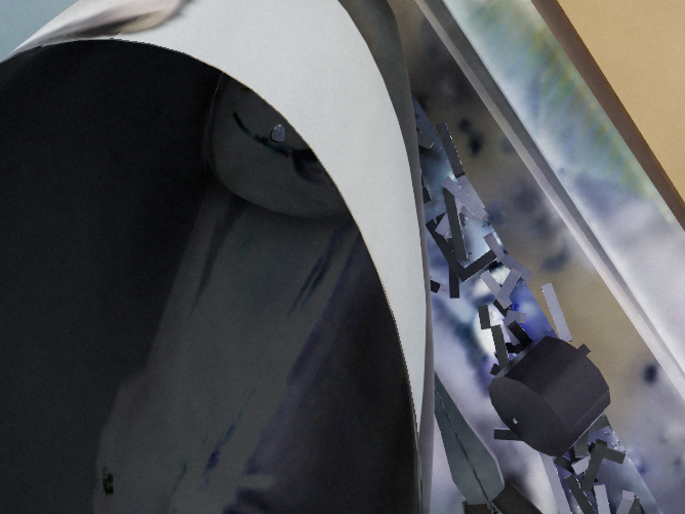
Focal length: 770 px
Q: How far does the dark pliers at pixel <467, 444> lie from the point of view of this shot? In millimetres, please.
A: Approximately 226 mm.
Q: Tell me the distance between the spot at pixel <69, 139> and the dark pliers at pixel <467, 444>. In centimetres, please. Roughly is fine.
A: Somewhere around 14 cm.
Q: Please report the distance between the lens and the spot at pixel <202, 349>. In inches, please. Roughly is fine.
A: The camera is 10 in from the spot at pixel <202, 349>.
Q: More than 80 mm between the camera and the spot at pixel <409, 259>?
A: Yes.
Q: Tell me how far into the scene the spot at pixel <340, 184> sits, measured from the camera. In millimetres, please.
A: Estimated at 137 mm.
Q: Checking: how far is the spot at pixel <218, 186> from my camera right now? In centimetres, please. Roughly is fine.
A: Roughly 25 cm from the viewpoint.
